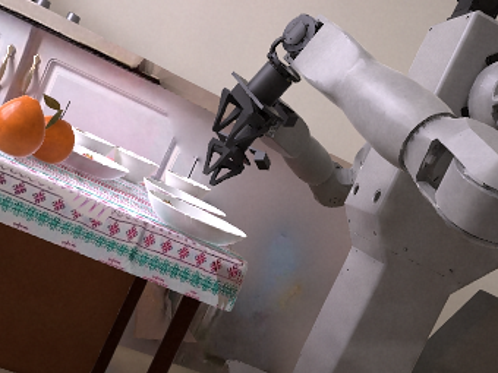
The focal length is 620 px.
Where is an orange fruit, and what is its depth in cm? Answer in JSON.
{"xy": [10, 135], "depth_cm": 89.7}
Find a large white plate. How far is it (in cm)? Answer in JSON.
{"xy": [217, 234], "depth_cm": 95.2}
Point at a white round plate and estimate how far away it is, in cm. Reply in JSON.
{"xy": [84, 166], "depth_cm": 109.7}
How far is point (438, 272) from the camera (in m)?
1.195
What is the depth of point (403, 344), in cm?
120.7
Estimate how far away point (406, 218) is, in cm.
117.1
